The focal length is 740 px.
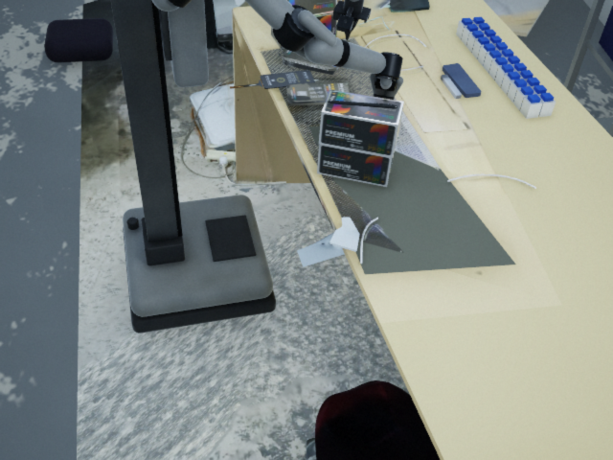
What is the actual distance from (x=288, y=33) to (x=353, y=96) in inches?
10.48

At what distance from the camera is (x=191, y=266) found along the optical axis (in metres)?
2.493

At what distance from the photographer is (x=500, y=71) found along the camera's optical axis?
225.4 centimetres

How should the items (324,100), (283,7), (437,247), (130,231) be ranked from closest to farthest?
(283,7), (437,247), (324,100), (130,231)

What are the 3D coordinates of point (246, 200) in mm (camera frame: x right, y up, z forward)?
(-222, 108, 2738)

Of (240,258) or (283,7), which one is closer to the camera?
(283,7)

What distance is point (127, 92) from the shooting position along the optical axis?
2019 mm

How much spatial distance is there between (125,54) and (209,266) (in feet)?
2.703

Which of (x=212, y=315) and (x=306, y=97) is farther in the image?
(x=212, y=315)

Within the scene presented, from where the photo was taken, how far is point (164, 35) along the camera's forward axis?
1.914m

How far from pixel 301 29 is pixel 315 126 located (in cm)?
45.8

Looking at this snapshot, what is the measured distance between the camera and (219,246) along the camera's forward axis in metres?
2.554

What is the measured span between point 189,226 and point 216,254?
0.573ft

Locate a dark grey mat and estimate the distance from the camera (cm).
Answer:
(437,231), 182.4 cm

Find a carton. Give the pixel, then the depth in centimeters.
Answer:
(373, 133), 181.3 centimeters

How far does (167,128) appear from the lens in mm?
2147

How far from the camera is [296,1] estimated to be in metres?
2.277

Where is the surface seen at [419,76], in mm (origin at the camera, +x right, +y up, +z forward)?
(350, 478, 2295)

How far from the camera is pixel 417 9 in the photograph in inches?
101.32
